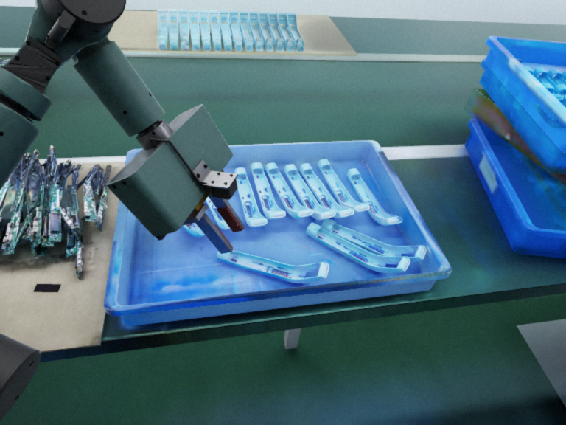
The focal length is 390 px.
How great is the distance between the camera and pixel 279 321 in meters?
0.518

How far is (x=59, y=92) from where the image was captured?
866 millimetres

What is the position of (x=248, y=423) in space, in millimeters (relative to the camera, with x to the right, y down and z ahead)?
(-103, 631, 1159)

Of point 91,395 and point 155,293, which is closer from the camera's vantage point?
point 155,293

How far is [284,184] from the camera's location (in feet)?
2.278

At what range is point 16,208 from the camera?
523mm

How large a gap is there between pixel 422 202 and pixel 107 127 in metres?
0.638

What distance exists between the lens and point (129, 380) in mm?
1215

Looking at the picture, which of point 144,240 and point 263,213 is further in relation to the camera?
point 263,213

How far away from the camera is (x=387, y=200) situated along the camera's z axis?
27.09 inches

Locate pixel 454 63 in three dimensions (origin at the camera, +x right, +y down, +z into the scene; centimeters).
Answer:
(51.7, -45.1, 116.7)

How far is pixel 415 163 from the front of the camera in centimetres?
78.6

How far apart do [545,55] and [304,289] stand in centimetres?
69.8

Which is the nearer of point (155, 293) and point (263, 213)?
point (155, 293)

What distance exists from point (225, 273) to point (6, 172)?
309mm

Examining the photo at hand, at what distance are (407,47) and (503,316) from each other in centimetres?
106.9

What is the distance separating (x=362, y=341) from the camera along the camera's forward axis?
1375 millimetres
